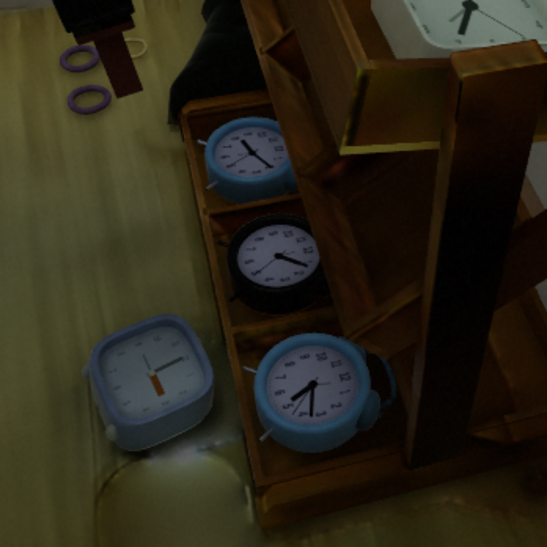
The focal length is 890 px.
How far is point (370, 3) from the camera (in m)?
0.47
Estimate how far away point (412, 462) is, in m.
0.62
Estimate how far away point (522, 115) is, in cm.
38.3
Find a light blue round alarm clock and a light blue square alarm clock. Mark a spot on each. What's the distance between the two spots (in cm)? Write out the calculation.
Light blue round alarm clock: at (321, 384), depth ≈ 67.4 cm
Light blue square alarm clock: at (131, 365), depth ≈ 68.8 cm
Offset in the image plane ≈ 14.9 cm
Depth offset = 68.8 - 67.4 = 1.4 cm
Distance = √(offset in the image plane² + depth offset²) = √(14.9² + 1.4²) = 15.0 cm
